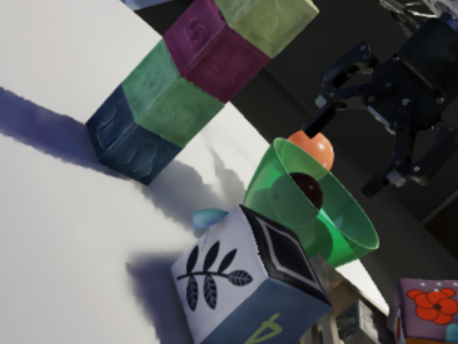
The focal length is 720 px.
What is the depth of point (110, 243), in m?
0.519
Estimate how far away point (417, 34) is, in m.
0.666
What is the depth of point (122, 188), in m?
0.592
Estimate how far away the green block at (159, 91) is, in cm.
58.5
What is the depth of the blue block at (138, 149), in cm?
61.4
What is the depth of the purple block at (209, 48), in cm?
57.3
